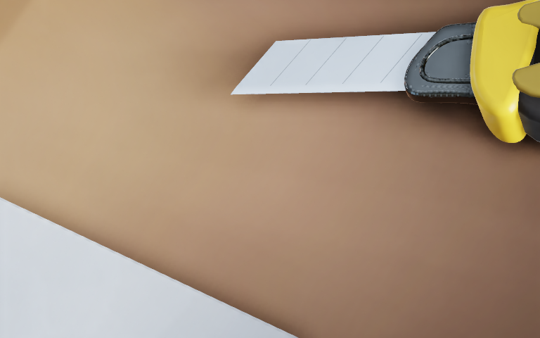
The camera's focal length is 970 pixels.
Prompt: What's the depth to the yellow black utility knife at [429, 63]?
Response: I'd say 24.8 centimeters.

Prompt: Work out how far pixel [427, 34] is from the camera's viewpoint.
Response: About 25.5 centimeters from the camera.

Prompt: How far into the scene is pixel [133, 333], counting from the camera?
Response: Roughly 23.6 centimeters from the viewpoint.

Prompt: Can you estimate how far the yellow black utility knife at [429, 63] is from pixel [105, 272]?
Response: I get 9.9 centimeters.

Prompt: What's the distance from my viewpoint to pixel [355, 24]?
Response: Roughly 28.0 centimeters.

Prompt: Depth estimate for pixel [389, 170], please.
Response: I'd say 25.2 centimeters.

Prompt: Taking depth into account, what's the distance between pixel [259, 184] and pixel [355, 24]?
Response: It's about 5.6 centimeters.

